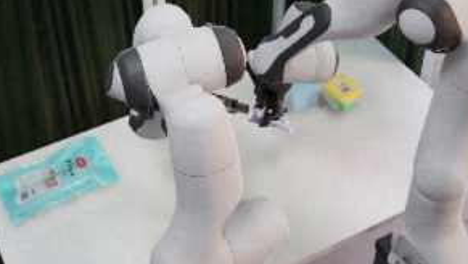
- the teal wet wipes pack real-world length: 0.28m.
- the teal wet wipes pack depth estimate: 1.96m.
